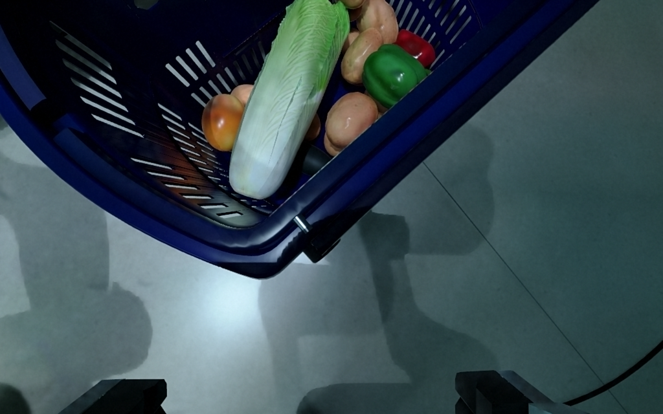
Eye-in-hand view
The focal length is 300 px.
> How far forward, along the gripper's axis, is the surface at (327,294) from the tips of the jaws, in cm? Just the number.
43.8
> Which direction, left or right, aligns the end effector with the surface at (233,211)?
left
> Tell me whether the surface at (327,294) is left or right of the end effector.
right
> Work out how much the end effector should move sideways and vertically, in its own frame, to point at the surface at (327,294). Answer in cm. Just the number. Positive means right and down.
[2.5, 8.5]
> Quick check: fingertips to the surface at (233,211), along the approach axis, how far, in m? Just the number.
0.189
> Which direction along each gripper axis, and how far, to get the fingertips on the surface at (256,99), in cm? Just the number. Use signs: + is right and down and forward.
[-6.9, -18.9, 27.8]
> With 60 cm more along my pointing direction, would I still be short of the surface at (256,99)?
no
